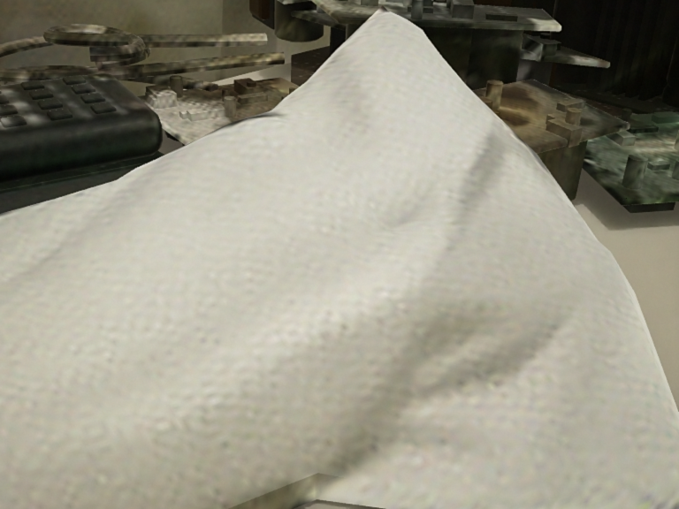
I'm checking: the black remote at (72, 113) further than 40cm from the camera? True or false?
False.
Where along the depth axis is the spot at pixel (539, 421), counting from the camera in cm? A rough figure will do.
Around 13cm.
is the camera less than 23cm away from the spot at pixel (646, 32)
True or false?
False.
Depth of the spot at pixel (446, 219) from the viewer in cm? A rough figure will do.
Around 16cm.
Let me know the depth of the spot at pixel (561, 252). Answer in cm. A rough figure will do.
Around 15cm.
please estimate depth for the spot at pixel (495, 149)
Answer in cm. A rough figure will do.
Around 17cm.
